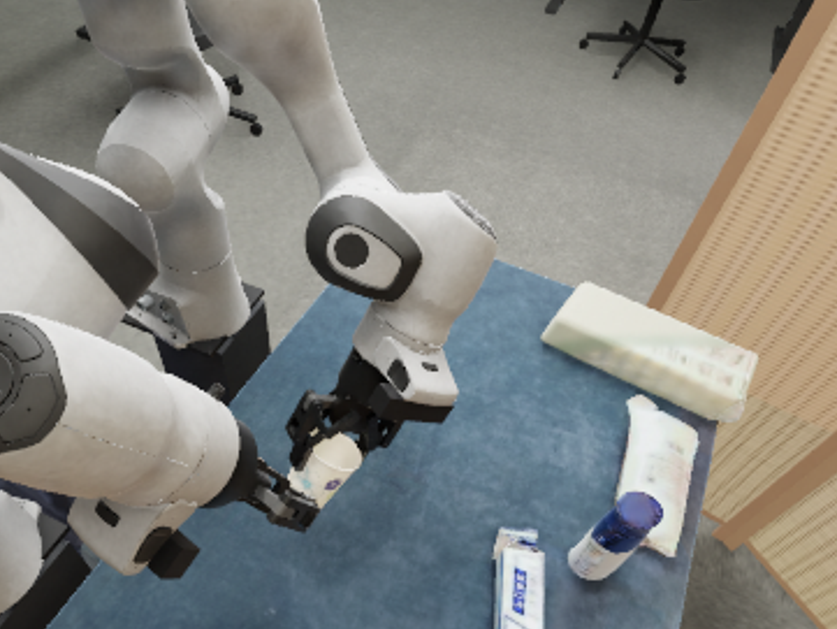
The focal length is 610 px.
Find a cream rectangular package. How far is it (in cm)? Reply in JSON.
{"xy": [708, 388], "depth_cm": 97.4}
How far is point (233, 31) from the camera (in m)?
0.498
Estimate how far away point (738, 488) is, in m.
1.587
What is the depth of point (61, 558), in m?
0.803
